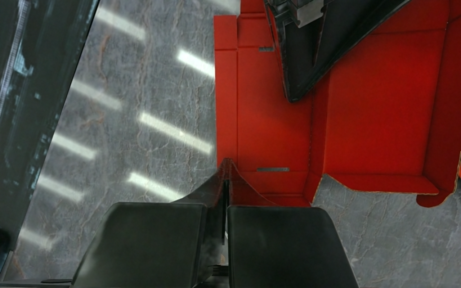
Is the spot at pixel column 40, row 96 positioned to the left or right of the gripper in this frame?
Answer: left
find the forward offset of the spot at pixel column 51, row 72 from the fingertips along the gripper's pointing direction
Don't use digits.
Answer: seven centimetres
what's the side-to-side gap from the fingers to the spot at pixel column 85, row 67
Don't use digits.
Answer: left: fifteen centimetres
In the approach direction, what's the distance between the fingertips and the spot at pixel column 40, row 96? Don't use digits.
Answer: six centimetres
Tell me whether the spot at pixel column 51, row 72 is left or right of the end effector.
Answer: left
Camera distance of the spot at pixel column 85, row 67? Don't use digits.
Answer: fifteen centimetres
